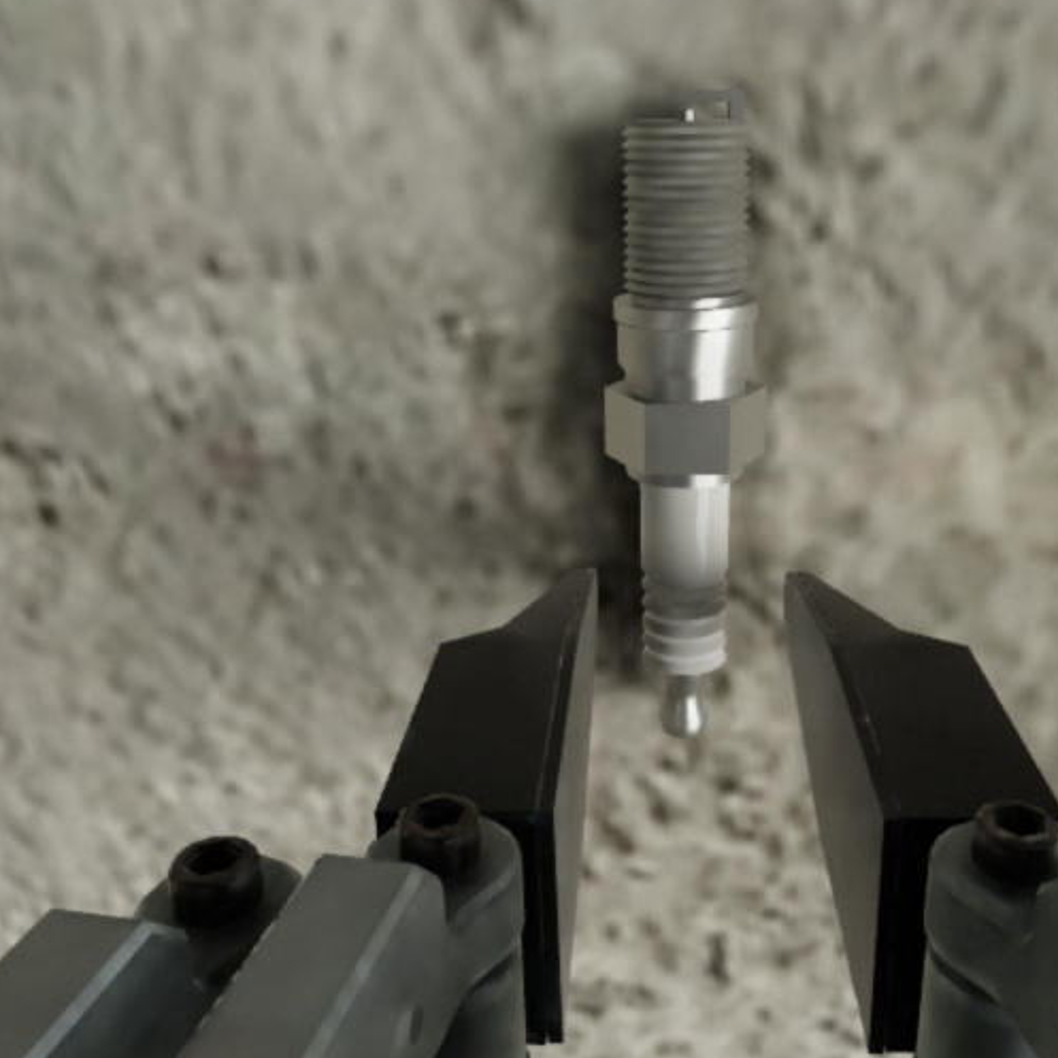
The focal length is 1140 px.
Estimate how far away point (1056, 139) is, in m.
0.128
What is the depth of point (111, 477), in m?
0.143
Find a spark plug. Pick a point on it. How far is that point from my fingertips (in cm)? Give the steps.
Where the fingertips would meet: at (690, 591), depth ≈ 13.8 cm
Spark plug: at (671, 341), depth ≈ 12.1 cm
Forward = object depth - fingertip depth = 12.1 - 13.8 = -1.7 cm
Right of the fingertips ≈ -0.3 cm
Down from the fingertips ≈ -2.8 cm
Total distance = √(forward² + right² + down²) = √((-1.7)² + (-0.3)² + (-2.8)²) = 3.3 cm
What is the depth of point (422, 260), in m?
0.134
